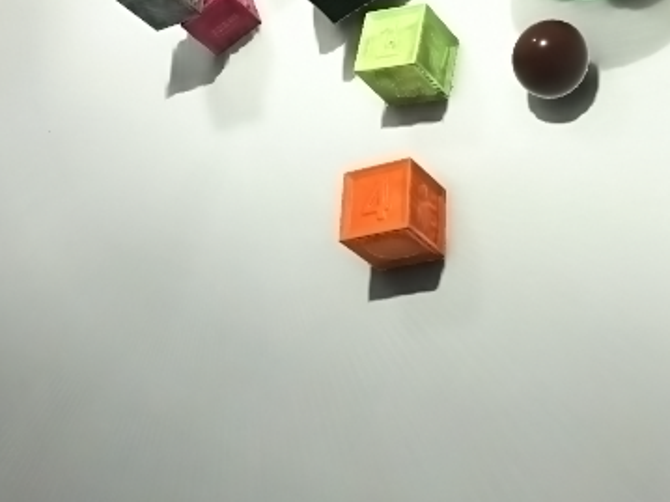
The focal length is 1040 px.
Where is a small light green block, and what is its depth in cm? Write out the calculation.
Position in the image: (422, 56)
Edges: (356, 60), (456, 48)
Apparent size = sqrt((456 - 356)^2 + (60 - 48)^2) = 101 px
Actual size ≈ 8.0 cm
Distance from the camera = focal length * actual size / apparent size = 1040 * 8.0 / 101 = 82.4 cm
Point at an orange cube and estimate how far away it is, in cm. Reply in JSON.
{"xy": [404, 213], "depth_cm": 69.0}
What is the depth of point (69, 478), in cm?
81.6
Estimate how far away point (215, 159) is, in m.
0.898
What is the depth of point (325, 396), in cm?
72.1
